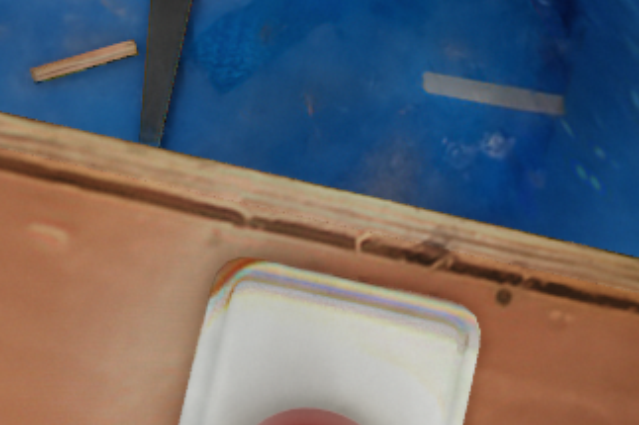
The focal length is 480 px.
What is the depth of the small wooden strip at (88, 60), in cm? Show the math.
Physical size ≈ 12.2 cm
Edge pixels: (32, 76), (136, 47)
Apparent size = √((136 - 32)² + (76 - 47)²) = 108 px
Depth = focal length · physical size / apparent size = 480 · 12.2 / 108 = 54.2 cm
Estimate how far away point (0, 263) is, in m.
0.212
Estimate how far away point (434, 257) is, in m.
0.214
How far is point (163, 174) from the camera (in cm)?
21.5
